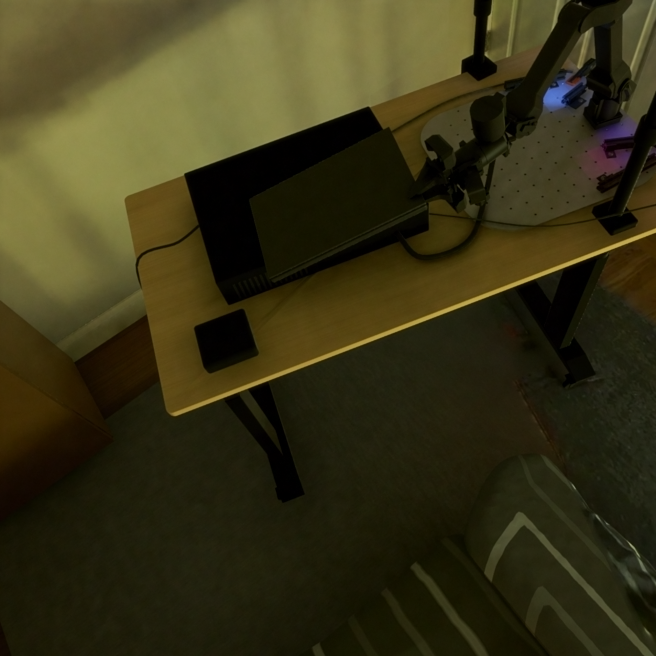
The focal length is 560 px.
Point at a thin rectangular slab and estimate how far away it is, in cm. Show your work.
Pixel: (361, 176)
Edge pixels: (258, 239), (408, 167)
Size in the image = sqrt((408 - 258)**2 + (239 - 167)**2) = 166 px
Real size ~ 33.9 cm
Depth = focal length * real size / size in the image = 560 * 33.9 / 166 = 114.4 cm
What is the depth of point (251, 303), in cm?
124.3
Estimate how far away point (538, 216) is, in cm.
123.3
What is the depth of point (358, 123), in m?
1.349
